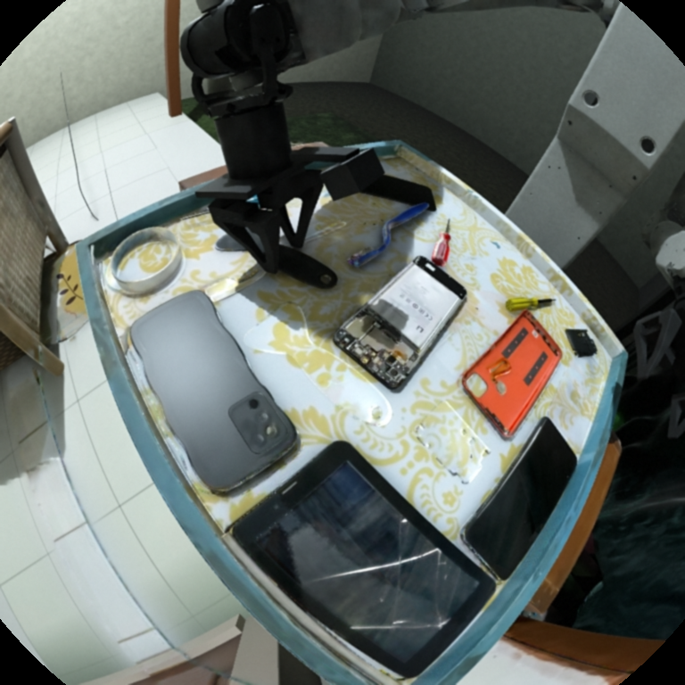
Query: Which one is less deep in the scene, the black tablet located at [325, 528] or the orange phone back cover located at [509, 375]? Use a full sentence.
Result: Depth-wise, of the black tablet located at [325, 528] and the orange phone back cover located at [509, 375], the nearer is the black tablet.
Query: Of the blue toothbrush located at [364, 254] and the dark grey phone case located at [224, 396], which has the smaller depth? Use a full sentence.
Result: Of the blue toothbrush located at [364, 254] and the dark grey phone case located at [224, 396], the one in front from the camera's view is the dark grey phone case.
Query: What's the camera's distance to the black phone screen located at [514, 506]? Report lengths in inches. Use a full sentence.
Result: From the lens, the black phone screen located at [514, 506] is about 8.4 inches away.
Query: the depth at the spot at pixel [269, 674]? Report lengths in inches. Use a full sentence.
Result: The spot at pixel [269, 674] appears at a camera distance of 8.0 inches.
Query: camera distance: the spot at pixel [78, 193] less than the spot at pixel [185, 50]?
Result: No.
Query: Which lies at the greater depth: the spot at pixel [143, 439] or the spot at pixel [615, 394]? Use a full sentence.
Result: Comparing the spot at pixel [615, 394] and the spot at pixel [143, 439], the more distant object is the spot at pixel [615, 394].
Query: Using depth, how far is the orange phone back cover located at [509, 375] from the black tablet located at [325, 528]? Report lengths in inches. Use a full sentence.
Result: Between the orange phone back cover located at [509, 375] and the black tablet located at [325, 528], the distance is 9.3 inches.
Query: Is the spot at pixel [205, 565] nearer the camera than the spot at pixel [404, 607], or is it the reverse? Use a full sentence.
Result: Between the spot at pixel [205, 565] and the spot at pixel [404, 607], the lens is nearest to the spot at pixel [404, 607].
